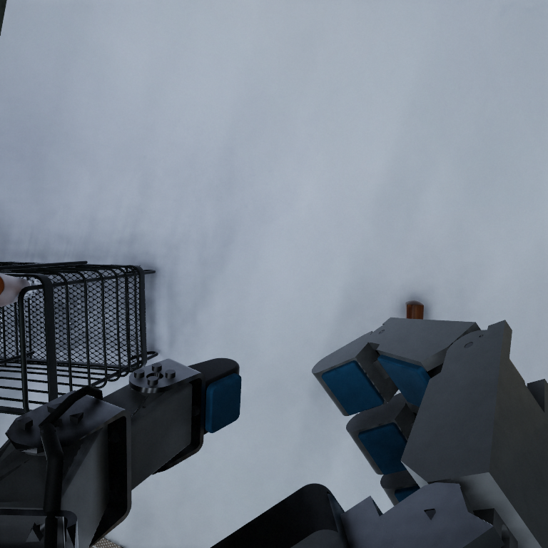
How far is pixel (392, 118) away from the black wire utensil holder at pixel (53, 388) in meters? Reply in plain English.
0.272 m or so.
Along the viewing direction, how far away is the black wire utensil holder at pixel (53, 388) in meters? Reply in plain English.
0.258 m, roughly.
Along the viewing direction, how far away is pixel (40, 178) in meters? Reply in plain English.
Pixel (40, 178) sits about 0.398 m away.
Camera-to-pixel (417, 232) range in meters? Reply in plain English.
0.324 m, roughly.
What's the camera's distance to pixel (458, 447) in meters? Reply in plain English.
Close to 0.103 m.
